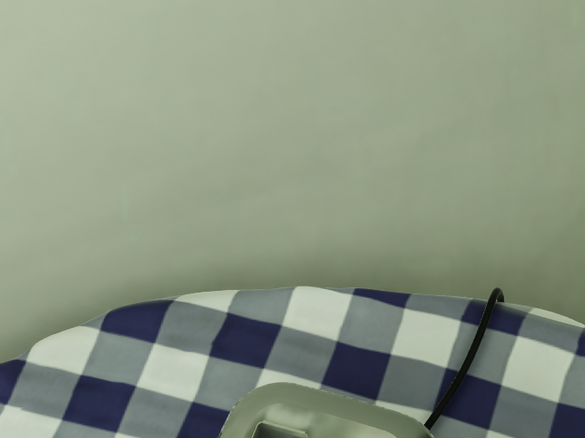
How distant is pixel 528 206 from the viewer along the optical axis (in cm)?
182.8

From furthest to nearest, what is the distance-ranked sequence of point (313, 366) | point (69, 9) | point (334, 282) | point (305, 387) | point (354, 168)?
1. point (334, 282)
2. point (354, 168)
3. point (313, 366)
4. point (69, 9)
5. point (305, 387)

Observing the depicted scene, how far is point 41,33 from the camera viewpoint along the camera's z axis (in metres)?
1.412

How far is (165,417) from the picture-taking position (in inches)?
58.16

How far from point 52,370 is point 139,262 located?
178 mm

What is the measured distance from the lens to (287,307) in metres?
1.529

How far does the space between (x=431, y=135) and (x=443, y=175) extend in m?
0.063

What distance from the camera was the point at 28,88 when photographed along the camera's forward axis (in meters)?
1.449

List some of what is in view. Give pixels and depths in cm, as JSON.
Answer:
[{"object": "toaster power cord", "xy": [463, 372], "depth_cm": 148.1}]

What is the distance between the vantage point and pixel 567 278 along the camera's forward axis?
1951 millimetres

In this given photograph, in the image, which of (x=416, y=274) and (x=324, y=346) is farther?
(x=416, y=274)

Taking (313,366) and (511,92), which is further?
(511,92)

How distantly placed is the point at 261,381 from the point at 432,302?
0.145 metres

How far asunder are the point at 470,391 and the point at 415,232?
330 millimetres

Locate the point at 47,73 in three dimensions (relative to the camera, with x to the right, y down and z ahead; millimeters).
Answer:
(-175, -104, 1445)

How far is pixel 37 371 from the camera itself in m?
1.508

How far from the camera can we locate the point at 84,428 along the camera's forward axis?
1.475 m

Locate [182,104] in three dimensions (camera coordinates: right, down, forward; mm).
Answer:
(-84, -87, 1529)
